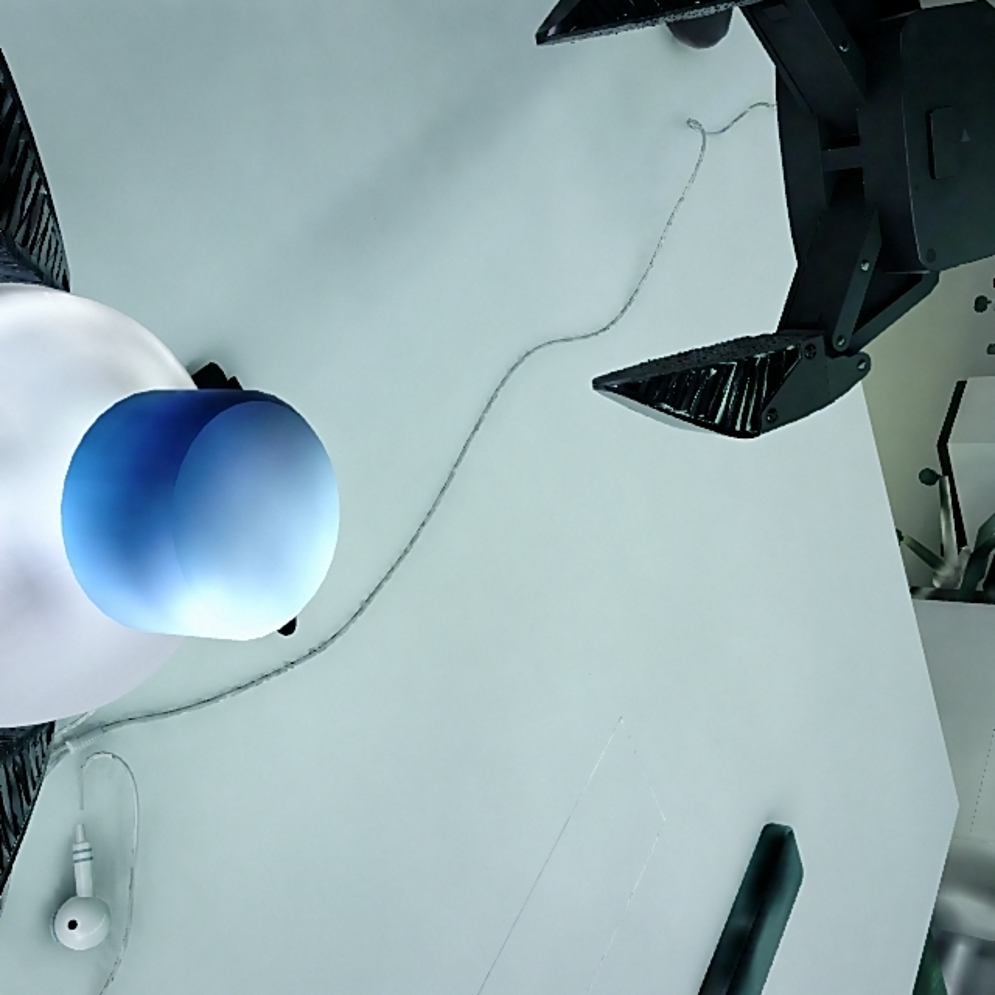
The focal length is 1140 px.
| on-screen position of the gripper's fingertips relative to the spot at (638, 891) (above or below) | above |
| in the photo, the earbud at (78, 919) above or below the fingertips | below |
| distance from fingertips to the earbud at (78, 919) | 7.0 in |
